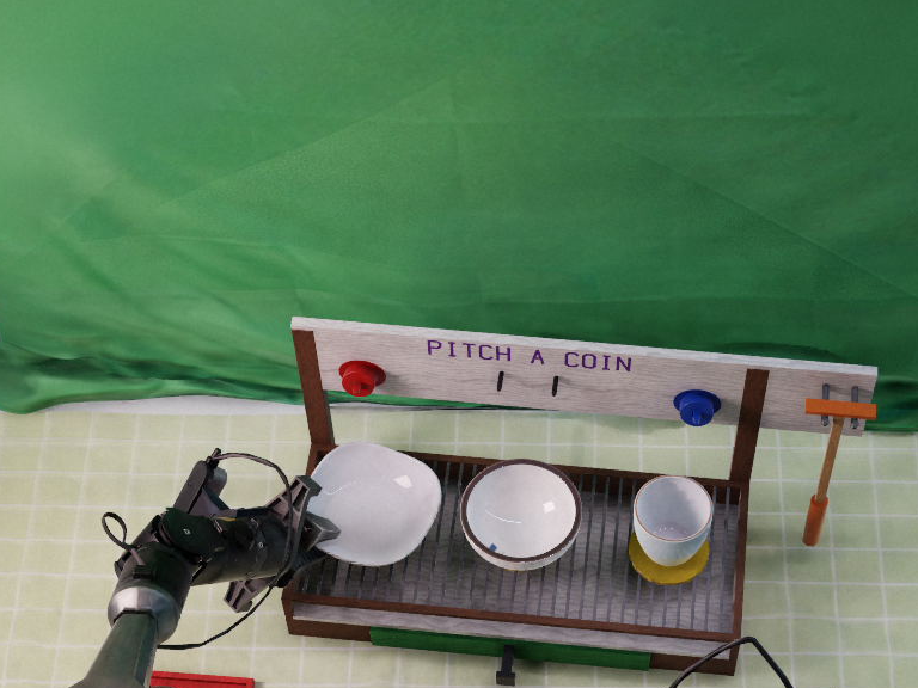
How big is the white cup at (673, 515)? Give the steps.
True size ≈ 8.6 cm
Edge pixels: (673, 474), (673, 565)
Size in pixels = 565 - 474 = 91 px
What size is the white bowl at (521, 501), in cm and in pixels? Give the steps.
True size ≈ 11.3 cm
Edge pixels: (460, 514), (582, 514)
Size in pixels = 582 - 460 = 122 px
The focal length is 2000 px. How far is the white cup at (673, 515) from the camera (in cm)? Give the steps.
Depth = focal length · true size / size in pixels = 2000 · 8.6 / 91 = 189.0 cm
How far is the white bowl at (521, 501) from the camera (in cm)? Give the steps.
Depth = focal length · true size / size in pixels = 2000 · 11.3 / 122 = 185.2 cm
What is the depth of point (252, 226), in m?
1.894
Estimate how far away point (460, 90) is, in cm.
170.4
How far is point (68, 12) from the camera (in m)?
1.657
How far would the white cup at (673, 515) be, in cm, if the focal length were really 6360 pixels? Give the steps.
Depth = focal length · true size / size in pixels = 6360 · 8.6 / 91 = 601.1 cm
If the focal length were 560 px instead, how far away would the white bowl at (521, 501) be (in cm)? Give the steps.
Depth = focal length · true size / size in pixels = 560 · 11.3 / 122 = 51.9 cm
